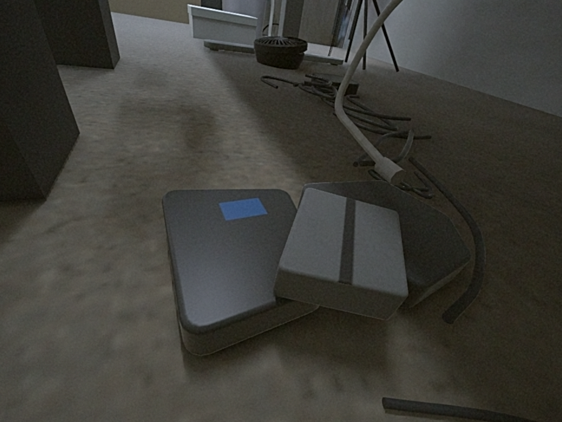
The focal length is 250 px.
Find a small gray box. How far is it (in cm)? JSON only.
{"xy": [358, 272], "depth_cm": 13.2}
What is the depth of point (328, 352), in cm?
15.2
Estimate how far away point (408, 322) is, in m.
0.176
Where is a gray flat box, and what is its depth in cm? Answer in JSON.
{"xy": [231, 254], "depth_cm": 16.1}
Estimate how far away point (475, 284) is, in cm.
20.3
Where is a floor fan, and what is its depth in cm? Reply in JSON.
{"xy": [284, 57], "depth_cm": 89.9}
